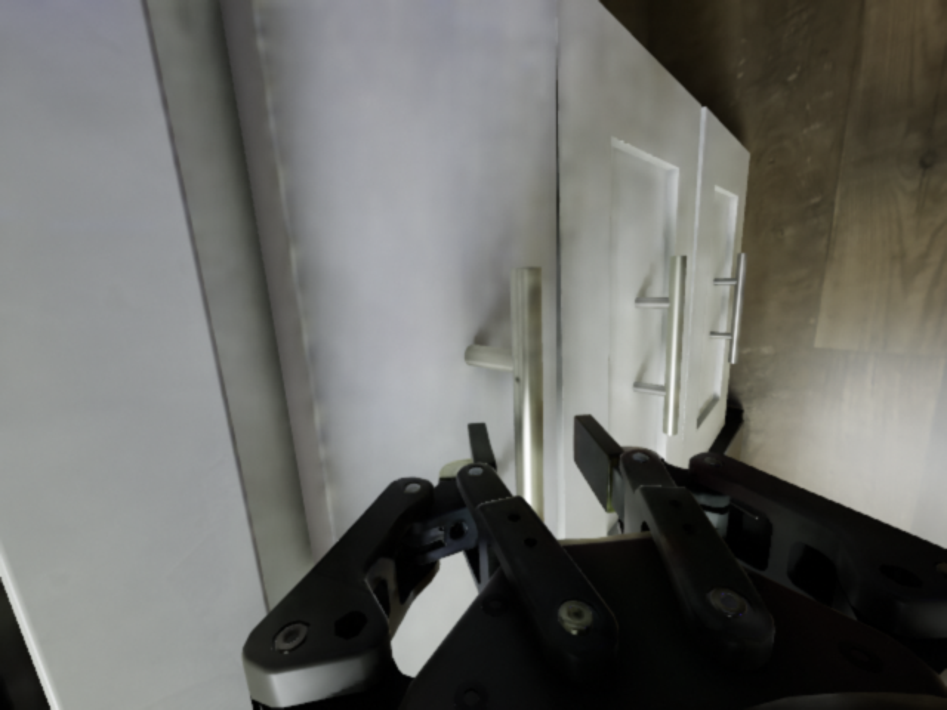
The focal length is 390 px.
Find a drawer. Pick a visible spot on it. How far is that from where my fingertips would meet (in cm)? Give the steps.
Where the fingertips would meet: at (530, 439), depth ≈ 16.6 cm
Drawer: at (716, 247), depth ≈ 55.0 cm
Forward = object depth - fingertip depth = 55.0 - 16.6 = 38.4 cm
Right of the fingertips ≈ 31.7 cm
Down from the fingertips ≈ -18.6 cm
Straight-line distance = √(forward² + right² + down²) = √(38.4² + 31.7² + (-18.6)²) = 53.2 cm
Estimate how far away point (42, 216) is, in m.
0.066
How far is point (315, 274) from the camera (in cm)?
11.9
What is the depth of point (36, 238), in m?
0.066
